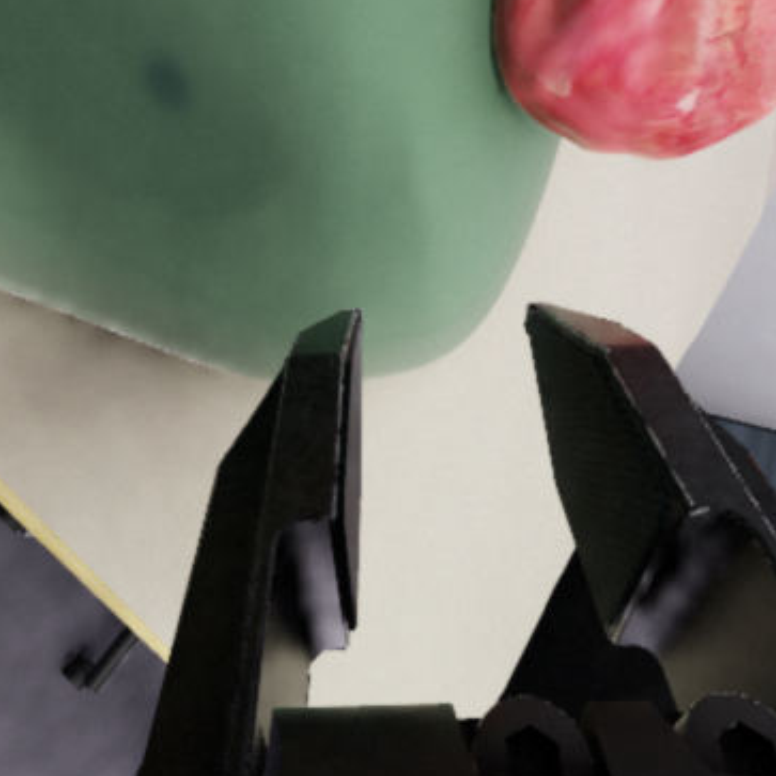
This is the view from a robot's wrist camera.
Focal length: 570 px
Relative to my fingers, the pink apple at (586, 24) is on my right.
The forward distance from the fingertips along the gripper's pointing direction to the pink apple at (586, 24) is 5.4 cm.
